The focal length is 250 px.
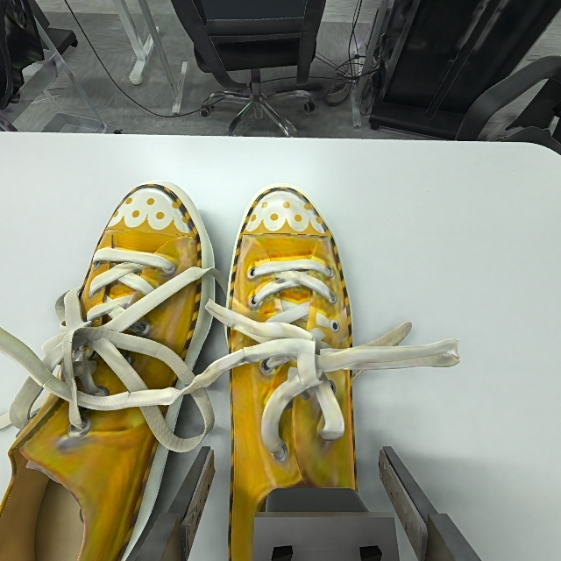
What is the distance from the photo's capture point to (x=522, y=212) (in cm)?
22.9

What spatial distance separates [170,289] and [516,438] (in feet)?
0.796

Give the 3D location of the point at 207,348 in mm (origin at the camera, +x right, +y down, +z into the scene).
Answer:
(-54, 50, 184)

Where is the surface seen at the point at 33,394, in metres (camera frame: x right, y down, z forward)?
(-0.107, 0.049, 0.108)

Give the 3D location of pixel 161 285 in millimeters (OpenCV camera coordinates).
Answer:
(-70, 3, 146)

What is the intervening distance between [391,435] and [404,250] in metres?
0.142

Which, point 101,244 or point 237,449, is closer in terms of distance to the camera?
point 237,449

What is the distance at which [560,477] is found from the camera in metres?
0.156

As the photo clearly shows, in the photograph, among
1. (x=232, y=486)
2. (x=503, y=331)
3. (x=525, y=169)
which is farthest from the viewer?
(x=525, y=169)

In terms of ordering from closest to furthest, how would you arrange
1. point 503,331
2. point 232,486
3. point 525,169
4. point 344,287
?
point 232,486
point 344,287
point 503,331
point 525,169

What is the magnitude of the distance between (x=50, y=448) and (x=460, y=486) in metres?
0.221

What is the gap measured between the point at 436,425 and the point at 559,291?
155 millimetres

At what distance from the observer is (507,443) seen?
162mm

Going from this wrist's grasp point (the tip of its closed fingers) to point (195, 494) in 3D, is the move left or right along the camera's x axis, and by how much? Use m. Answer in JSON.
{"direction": "left", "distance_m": 0.044}

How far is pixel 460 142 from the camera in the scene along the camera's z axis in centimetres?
26.2

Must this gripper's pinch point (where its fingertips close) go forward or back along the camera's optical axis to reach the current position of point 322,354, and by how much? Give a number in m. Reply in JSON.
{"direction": "back", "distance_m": 0.021}

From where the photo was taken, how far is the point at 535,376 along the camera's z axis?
17.7cm

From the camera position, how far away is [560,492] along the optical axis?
15.3 cm

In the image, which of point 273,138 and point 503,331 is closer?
point 503,331

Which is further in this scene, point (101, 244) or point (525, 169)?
point (525, 169)

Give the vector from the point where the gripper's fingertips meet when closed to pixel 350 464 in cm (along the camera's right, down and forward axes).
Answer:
(2.5, -0.8, -1.3)

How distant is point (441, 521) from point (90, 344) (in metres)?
0.162

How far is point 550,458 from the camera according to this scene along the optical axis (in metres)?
0.159

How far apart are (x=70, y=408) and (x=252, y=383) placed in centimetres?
8.0

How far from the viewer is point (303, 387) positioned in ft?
0.341

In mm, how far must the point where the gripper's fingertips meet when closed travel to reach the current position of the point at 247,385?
47

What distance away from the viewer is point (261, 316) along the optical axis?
0.469 ft
